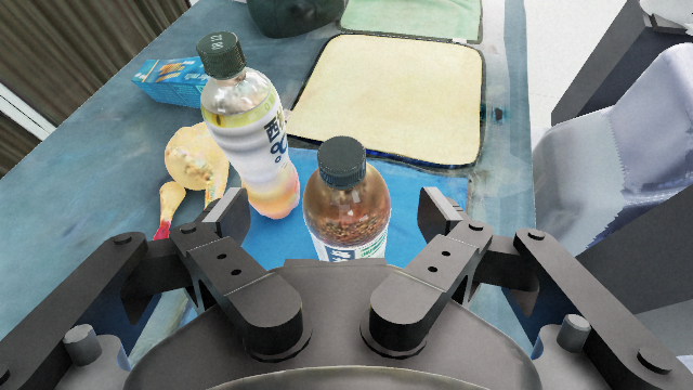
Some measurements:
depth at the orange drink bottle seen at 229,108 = 22.9 cm.
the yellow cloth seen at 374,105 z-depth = 47.5 cm.
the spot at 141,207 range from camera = 40.0 cm.
